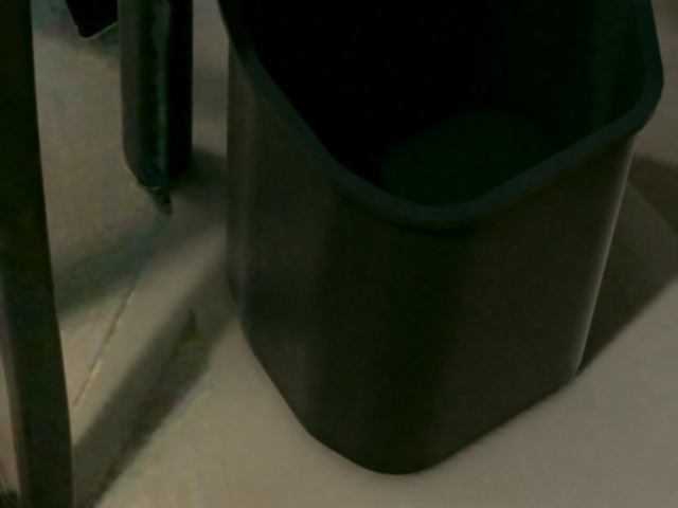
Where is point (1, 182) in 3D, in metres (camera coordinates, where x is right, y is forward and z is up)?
(-0.181, 1.208, 0.038)

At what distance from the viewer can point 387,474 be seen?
5.106 ft

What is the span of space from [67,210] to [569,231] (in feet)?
1.411

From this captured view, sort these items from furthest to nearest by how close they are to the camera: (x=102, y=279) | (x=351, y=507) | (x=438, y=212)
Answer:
(x=102, y=279)
(x=351, y=507)
(x=438, y=212)

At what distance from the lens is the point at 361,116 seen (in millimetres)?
1679

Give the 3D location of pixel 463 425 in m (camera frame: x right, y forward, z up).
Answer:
(0.085, 1.539, -0.117)

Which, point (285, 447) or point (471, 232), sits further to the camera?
point (285, 447)

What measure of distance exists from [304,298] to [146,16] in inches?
9.27

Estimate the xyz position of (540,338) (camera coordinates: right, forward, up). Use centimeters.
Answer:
(13.6, 151.6, -5.7)

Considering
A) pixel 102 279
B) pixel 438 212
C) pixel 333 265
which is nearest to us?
pixel 438 212

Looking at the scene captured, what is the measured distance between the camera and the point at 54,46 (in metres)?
1.776

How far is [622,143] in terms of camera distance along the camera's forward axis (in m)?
1.387

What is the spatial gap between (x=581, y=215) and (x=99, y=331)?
15.20 inches

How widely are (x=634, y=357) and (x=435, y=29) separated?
0.278 m

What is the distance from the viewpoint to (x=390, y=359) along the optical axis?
1442 mm

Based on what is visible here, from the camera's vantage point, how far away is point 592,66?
1.566 meters

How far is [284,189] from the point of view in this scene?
55.88 inches

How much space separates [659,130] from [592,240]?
0.323 m

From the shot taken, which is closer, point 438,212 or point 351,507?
point 438,212

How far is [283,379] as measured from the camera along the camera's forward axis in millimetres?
1567

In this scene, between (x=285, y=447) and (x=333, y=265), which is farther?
(x=285, y=447)

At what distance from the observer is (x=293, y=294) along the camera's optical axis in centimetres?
148.1

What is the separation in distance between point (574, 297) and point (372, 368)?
15.0cm
